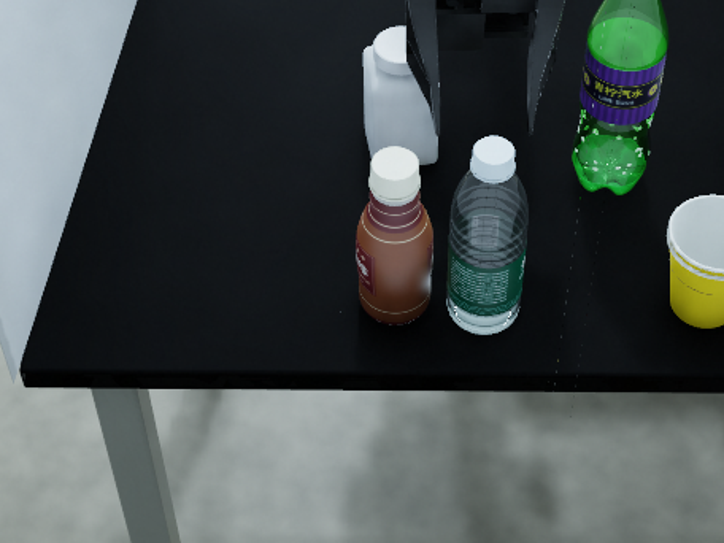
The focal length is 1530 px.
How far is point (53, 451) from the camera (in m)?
2.04
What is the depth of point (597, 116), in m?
1.23
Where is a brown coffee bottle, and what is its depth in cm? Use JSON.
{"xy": [404, 288], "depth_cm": 117.7}
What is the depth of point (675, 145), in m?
1.33
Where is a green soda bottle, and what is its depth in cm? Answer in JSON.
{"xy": [645, 97], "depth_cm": 120.3}
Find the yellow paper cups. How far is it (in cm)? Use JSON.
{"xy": [712, 259], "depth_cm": 121.5}
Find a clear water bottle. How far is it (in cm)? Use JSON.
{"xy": [496, 278], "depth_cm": 115.0}
